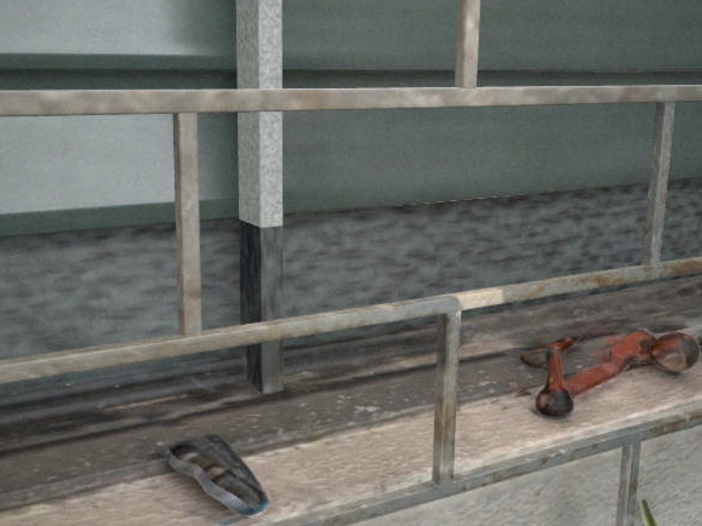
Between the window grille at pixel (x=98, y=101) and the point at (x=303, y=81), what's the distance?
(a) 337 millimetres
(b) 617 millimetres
a
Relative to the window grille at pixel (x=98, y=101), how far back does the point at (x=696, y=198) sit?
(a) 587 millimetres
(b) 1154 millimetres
a
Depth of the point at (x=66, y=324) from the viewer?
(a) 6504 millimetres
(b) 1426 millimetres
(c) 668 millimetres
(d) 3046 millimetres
c
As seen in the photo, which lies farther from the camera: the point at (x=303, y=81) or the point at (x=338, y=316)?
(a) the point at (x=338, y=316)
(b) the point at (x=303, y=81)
b
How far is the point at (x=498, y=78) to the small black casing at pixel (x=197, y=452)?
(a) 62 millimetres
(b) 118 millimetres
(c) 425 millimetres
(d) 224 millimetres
c
